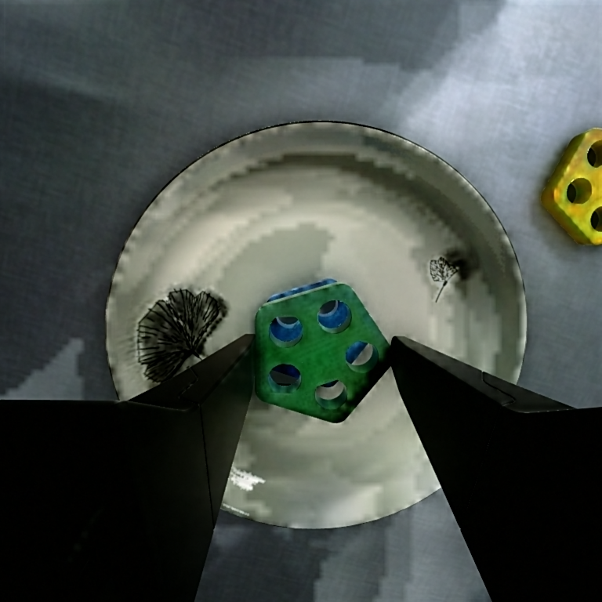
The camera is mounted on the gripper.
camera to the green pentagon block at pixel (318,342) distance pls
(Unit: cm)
10.5
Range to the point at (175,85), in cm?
13.4
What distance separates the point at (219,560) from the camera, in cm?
17.3
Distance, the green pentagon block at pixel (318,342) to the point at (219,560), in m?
0.165
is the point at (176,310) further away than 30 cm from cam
Nope.
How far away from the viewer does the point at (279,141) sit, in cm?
11.3
